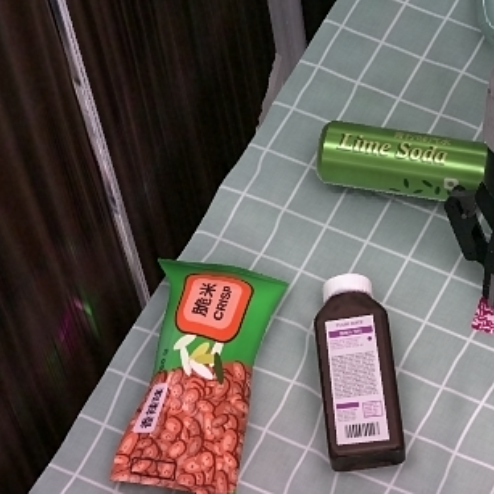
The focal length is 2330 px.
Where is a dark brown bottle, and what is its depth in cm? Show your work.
Location: (367, 335)
Endpoints: (348, 291), (369, 468)
Size in pixels = sqrt((369 - 348)^2 + (468 - 291)^2) = 178 px
Real size: about 14.7 cm
Depth = focal length * real size / size in pixels = 2330 * 14.7 / 178 = 192.4 cm
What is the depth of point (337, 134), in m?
1.973
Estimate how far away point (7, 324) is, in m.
1.984
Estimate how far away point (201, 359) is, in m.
1.869
